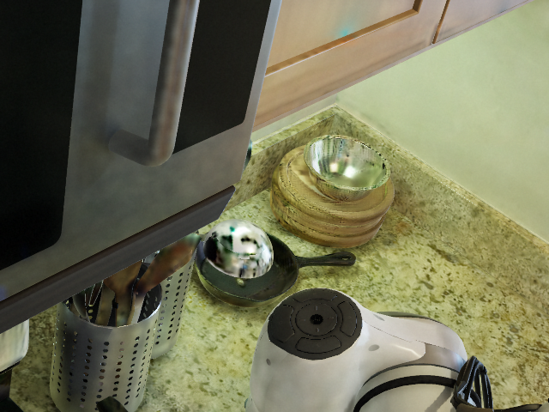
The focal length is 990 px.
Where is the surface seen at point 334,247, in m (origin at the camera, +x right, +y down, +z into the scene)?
(0.096, 0.066, 1.570)

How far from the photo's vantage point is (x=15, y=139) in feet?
1.784

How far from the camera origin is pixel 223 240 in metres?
1.175

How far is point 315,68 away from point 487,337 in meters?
0.718

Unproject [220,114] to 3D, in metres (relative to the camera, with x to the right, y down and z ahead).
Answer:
(-0.038, -0.064, 0.689)

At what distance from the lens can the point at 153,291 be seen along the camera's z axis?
1196 mm

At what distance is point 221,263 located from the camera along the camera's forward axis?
3.852 ft

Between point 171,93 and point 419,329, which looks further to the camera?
point 419,329

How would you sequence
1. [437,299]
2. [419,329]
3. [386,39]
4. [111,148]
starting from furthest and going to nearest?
1. [437,299]
2. [386,39]
3. [419,329]
4. [111,148]

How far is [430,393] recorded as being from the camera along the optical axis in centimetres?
73.8

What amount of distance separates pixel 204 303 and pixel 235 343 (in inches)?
3.32

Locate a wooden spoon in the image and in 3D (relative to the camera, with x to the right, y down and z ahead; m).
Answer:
(183, 255), at (-0.109, 0.059, 1.173)

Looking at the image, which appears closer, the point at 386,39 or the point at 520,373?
the point at 386,39

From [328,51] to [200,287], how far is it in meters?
0.612

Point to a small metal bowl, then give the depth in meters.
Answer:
[359, 165], 1.594 meters

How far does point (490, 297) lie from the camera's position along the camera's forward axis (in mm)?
1560

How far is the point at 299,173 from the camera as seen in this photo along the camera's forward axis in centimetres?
158.4

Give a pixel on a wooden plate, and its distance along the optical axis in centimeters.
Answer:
(305,220), 152.7 centimeters

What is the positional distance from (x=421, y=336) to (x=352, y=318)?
6.8cm

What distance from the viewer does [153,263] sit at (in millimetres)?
1161
